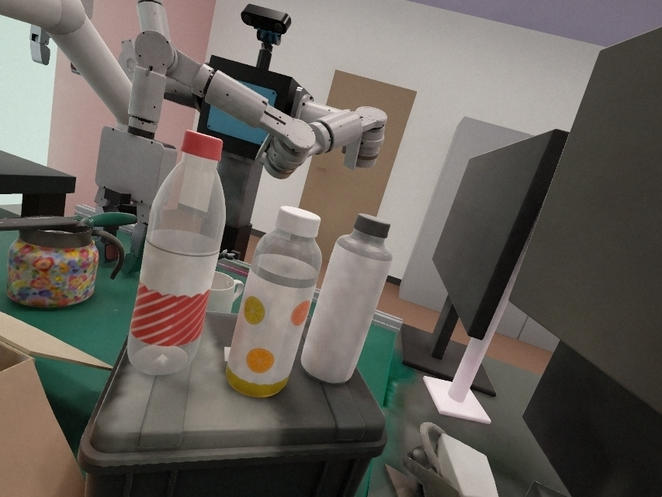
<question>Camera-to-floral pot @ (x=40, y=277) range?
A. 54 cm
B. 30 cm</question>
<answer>A. 54 cm</answer>
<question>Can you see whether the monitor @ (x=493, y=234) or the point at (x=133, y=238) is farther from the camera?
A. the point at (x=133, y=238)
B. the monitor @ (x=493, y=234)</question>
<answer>A. the point at (x=133, y=238)</answer>
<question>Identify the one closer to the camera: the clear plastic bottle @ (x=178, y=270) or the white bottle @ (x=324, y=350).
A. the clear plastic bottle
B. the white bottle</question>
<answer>A. the clear plastic bottle</answer>
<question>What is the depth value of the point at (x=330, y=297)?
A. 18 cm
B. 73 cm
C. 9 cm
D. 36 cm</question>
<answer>D. 36 cm</answer>
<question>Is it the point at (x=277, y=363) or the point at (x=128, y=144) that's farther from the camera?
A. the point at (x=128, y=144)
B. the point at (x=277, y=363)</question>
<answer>A. the point at (x=128, y=144)</answer>
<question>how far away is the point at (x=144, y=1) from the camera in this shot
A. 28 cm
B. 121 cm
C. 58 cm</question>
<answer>B. 121 cm</answer>
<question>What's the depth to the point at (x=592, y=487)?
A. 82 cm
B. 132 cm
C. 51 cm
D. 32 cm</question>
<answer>D. 32 cm</answer>
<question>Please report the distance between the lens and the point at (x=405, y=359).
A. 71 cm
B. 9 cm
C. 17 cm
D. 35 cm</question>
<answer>A. 71 cm</answer>
